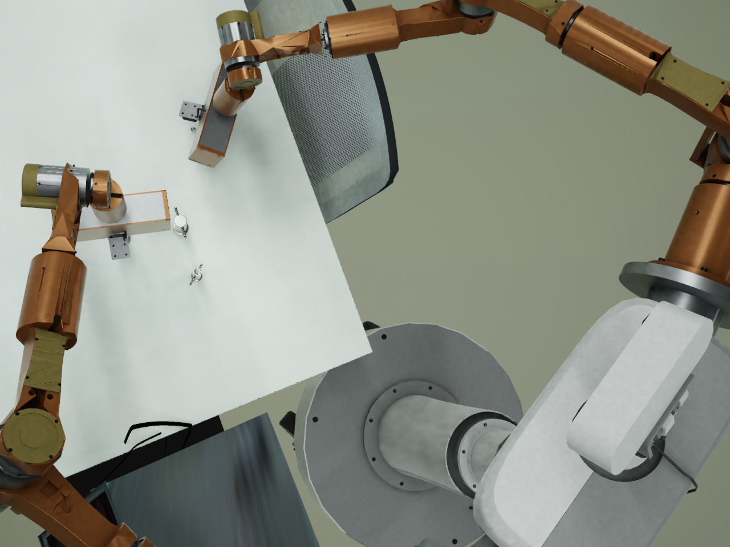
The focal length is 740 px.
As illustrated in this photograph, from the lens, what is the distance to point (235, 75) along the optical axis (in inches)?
39.62

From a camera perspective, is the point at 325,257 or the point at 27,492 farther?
the point at 325,257

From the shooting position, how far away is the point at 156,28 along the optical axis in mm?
1300

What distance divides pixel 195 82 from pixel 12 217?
38.1cm

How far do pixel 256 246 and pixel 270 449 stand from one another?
368mm

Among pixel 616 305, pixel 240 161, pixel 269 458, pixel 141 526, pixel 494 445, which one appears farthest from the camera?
pixel 240 161

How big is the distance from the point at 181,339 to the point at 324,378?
0.51 m

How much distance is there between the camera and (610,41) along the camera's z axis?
2.949ft

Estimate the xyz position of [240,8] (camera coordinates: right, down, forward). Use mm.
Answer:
(-225, -479, 1342)

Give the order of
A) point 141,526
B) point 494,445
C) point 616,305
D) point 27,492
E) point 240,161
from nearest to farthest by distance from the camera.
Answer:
point 27,492 → point 616,305 → point 141,526 → point 494,445 → point 240,161

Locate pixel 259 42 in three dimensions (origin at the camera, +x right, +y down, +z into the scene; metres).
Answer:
(-0.143, -0.314, 1.011)

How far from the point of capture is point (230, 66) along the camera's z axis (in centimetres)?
101.7

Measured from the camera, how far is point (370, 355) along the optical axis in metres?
1.73

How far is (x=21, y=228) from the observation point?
120.7cm

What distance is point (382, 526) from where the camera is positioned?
66.33 inches

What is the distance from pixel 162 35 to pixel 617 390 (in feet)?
3.38

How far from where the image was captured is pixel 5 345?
3.872 ft

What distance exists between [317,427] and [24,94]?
0.91 m

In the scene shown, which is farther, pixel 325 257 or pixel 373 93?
pixel 325 257

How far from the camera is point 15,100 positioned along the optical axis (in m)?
1.23

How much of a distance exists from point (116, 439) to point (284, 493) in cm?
30.8

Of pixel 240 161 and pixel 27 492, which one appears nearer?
pixel 27 492

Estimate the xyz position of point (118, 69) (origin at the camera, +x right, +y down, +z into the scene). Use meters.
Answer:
(-0.422, -0.351, 1.276)
